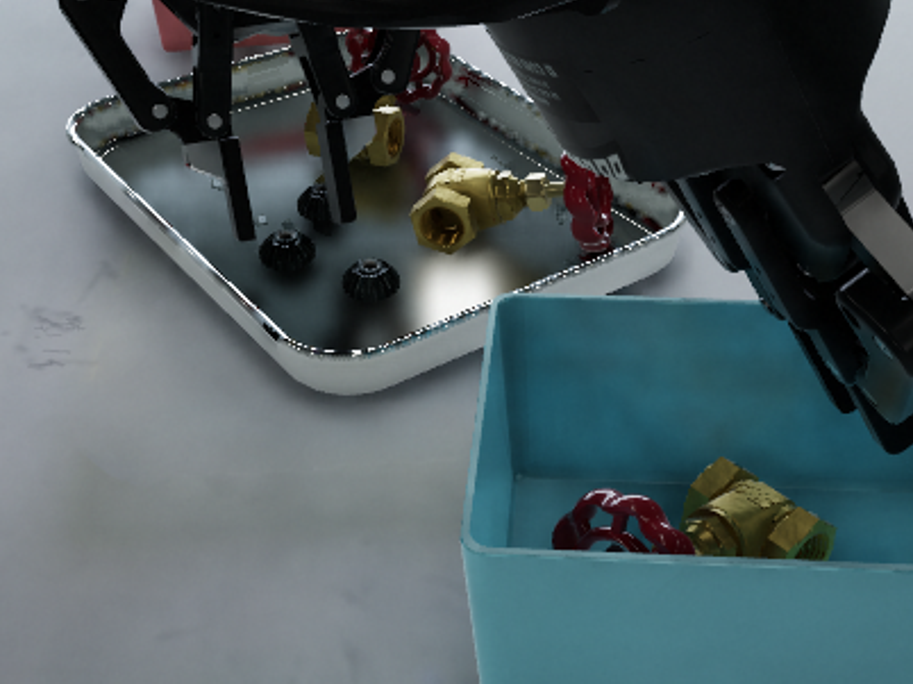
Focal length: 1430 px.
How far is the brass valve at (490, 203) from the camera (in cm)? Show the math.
True size ≈ 7.5 cm
Edge pixels: (416, 203), (610, 203)
Size in pixels = 610 - 416 = 194 px
Depth = focal length · true size / size in pixels = 1430 · 7.5 / 194 = 55.3 cm
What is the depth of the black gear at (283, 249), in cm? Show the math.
True size ≈ 2.1 cm
Edge pixels: (258, 249), (315, 249)
Size in pixels = 315 - 258 = 57 px
Depth = focal length · true size / size in pixels = 1430 · 2.1 / 57 = 52.7 cm
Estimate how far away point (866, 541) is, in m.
0.42
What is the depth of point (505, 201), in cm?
54.0
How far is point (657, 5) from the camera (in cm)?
24.4
